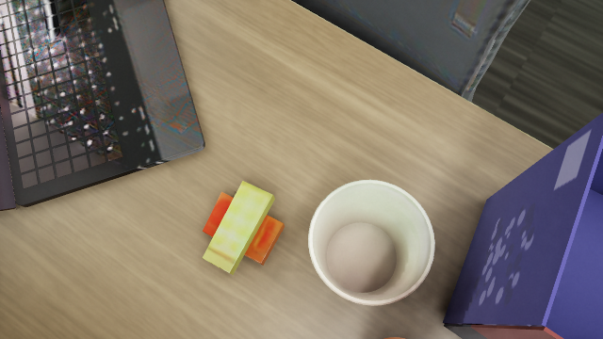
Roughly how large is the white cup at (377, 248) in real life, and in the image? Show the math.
Physical span ≈ 9.5 cm
Edge pixels: (326, 197), (416, 288)
Apparent span = √((416 − 326)² + (288 − 197)²) = 128 px
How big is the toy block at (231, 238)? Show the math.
Physical span ≈ 8.1 cm
Edge pixels: (217, 266), (259, 188)
Apparent span = √((259 − 217)² + (266 − 188)²) = 89 px
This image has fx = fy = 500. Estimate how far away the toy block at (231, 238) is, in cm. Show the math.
Depth = focal length × physical span ÷ apparent span = 500 × 8.1 ÷ 89 = 45.5 cm
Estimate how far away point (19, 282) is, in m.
0.488
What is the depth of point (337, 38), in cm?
55.1
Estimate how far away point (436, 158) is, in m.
0.506
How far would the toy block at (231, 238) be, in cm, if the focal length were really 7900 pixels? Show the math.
Depth = focal length × physical span ÷ apparent span = 7900 × 8.1 ÷ 89 = 719.0 cm
